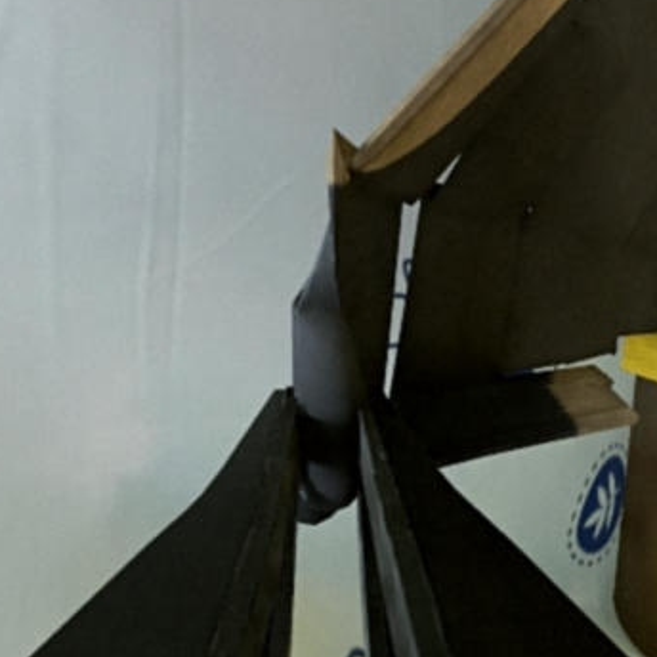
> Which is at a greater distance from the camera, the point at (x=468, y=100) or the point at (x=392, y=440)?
The point at (x=468, y=100)
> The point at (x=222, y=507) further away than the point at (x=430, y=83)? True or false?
False
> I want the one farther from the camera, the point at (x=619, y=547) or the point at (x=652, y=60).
The point at (x=619, y=547)
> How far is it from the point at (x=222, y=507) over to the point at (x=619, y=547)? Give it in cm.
64.8 centimeters
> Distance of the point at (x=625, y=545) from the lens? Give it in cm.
56.1 centimeters
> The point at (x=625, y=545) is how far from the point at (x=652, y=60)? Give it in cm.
54.3 centimeters
